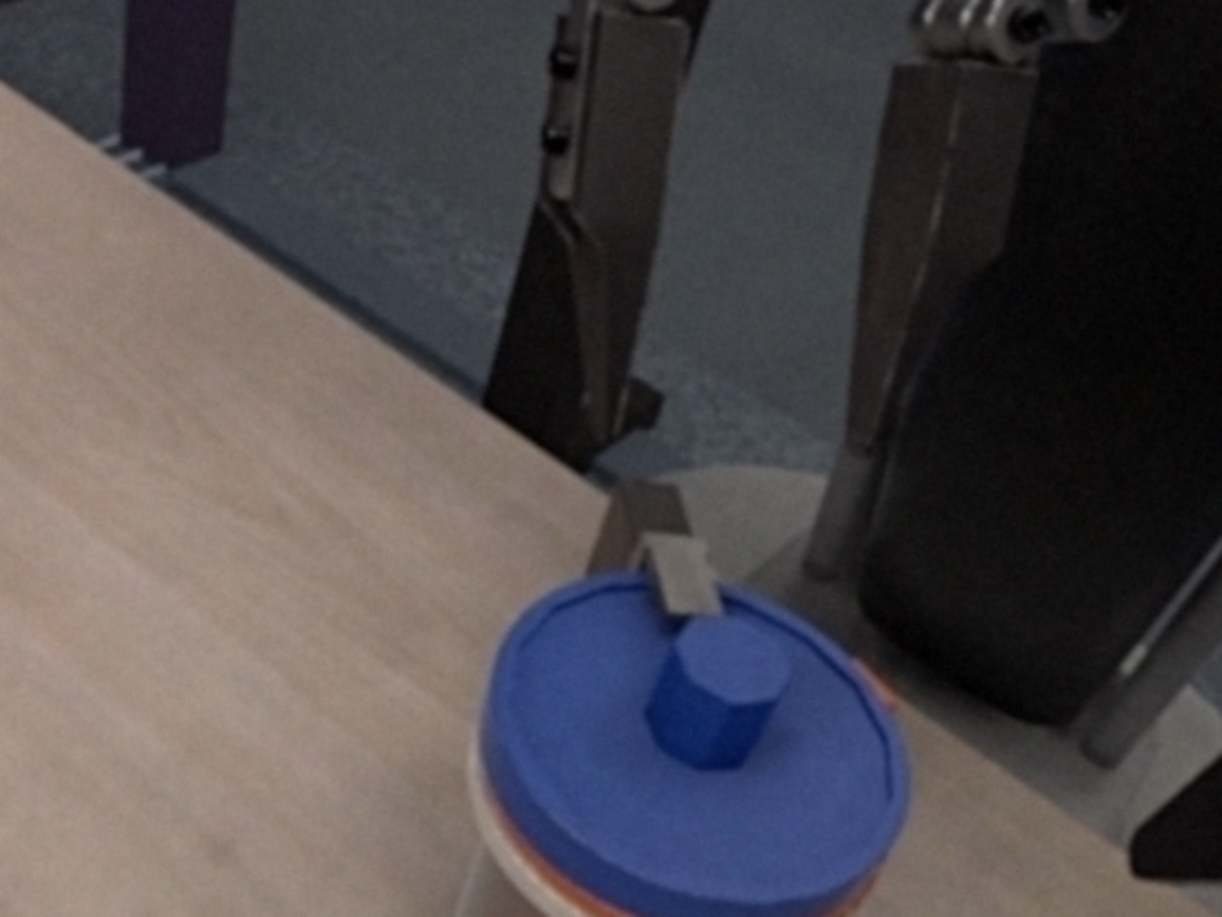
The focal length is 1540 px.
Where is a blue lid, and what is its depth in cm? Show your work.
Position in the image: (752, 705)
Edge pixels: (495, 657), (887, 853)
Apparent size = √((887 - 495)² + (853 - 657)²) = 438 px
Real size ≈ 6.8 cm
Distance from the camera = focal length · real size / apparent size = 1540 · 6.8 / 438 = 23.9 cm
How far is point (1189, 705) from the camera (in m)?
1.017
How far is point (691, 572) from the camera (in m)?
0.263
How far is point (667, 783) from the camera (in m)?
0.238
